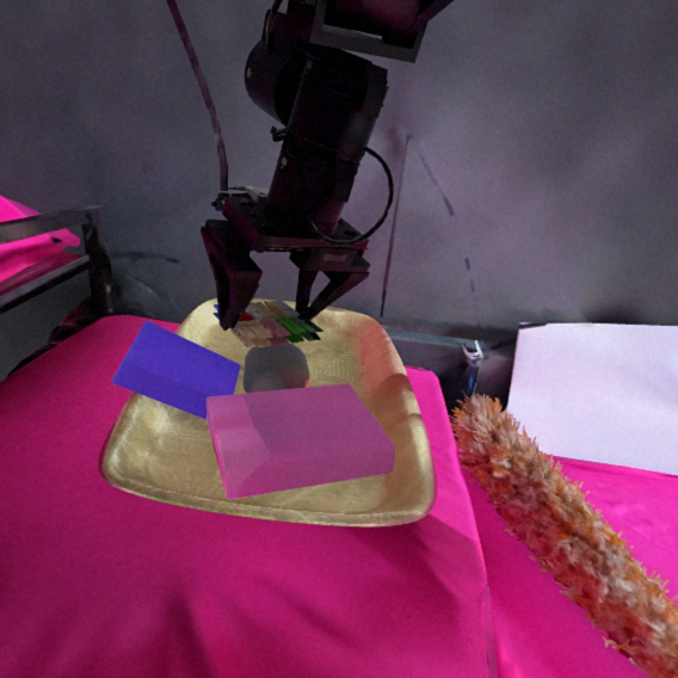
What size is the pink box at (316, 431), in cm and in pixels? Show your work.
Physical span ≈ 12.5 cm
Edge pixels: (213, 449), (378, 421)
Span in pixels = √((378 − 213)² + (449 − 421)²) = 167 px
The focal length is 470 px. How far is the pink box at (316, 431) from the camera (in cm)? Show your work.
Distance = focal length × physical span / span in pixels = 470 × 12.5 / 167 = 35.2 cm
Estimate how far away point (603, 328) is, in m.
0.554
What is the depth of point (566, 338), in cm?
56.1
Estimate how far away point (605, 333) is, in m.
0.554
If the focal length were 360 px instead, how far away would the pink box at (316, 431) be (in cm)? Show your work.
Distance = focal length × physical span / span in pixels = 360 × 12.5 / 167 = 26.9 cm
